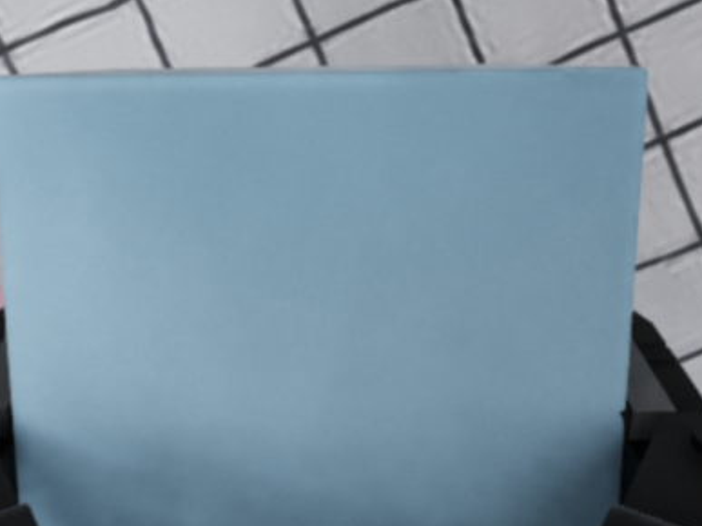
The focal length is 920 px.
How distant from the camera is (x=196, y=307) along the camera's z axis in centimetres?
10.2

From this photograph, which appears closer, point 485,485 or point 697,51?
point 485,485

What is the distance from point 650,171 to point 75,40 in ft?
0.647

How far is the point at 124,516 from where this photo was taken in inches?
4.20

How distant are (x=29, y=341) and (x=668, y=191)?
0.859 ft

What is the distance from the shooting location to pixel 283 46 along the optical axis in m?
0.303

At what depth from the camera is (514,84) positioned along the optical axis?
9.9 centimetres

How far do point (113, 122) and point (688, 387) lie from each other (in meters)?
0.078

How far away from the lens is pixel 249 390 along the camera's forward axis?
10.4 centimetres

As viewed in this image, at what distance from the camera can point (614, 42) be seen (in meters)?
0.308

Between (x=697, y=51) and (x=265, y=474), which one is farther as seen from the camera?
(x=697, y=51)

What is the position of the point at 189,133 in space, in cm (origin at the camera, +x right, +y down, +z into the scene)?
(-1.7, -1.4, 9.8)

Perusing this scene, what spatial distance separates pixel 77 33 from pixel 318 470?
23.3 centimetres

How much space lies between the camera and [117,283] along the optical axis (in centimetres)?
10.1

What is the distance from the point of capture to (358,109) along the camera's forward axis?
0.322 feet

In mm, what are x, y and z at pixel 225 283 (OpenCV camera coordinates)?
(-14, 2, 101)

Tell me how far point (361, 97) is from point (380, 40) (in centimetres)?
21.4

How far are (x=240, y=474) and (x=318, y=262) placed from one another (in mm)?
27

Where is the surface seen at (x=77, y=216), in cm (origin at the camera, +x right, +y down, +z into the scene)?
(-3.0, -0.5, 9.9)

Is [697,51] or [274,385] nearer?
[274,385]

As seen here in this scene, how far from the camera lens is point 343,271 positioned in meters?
0.102
